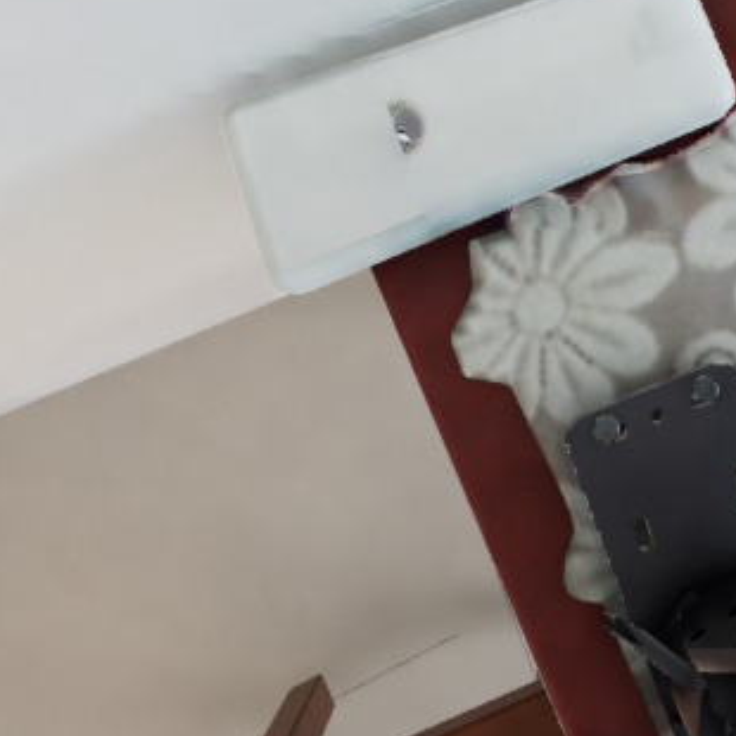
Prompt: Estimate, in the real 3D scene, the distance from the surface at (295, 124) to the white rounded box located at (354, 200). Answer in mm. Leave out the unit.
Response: 37

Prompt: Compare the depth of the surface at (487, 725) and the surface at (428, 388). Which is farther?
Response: surface at (487, 725)

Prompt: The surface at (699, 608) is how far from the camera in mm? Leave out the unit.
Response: 349

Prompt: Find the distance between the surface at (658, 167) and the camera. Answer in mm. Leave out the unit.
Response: 380

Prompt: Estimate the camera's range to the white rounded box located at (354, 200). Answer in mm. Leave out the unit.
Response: 372

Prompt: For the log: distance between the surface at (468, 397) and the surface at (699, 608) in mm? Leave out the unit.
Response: 112

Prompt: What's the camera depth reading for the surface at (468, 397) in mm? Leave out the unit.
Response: 395

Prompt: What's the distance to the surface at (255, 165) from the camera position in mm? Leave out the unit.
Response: 377

